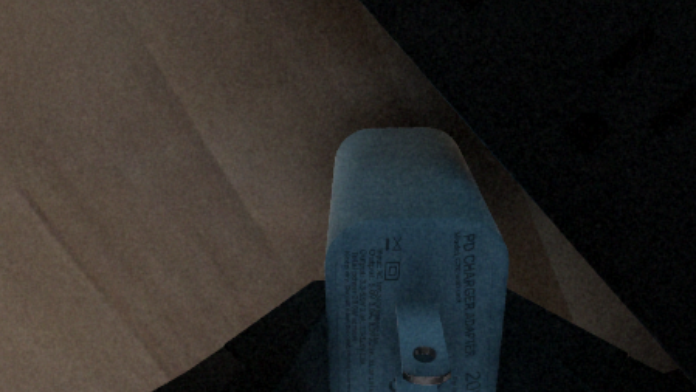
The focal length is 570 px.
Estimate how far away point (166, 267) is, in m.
0.15
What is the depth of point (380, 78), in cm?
12.9
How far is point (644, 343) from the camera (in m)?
0.16
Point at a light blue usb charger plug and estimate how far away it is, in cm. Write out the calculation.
Pixel: (427, 281)
Edges: (325, 292), (506, 292)
Size in the image = 506 - 325 = 181 px
Physical size ~ 2.8 cm
Depth = focal length * physical size / size in the image = 570 * 2.8 / 181 = 8.8 cm
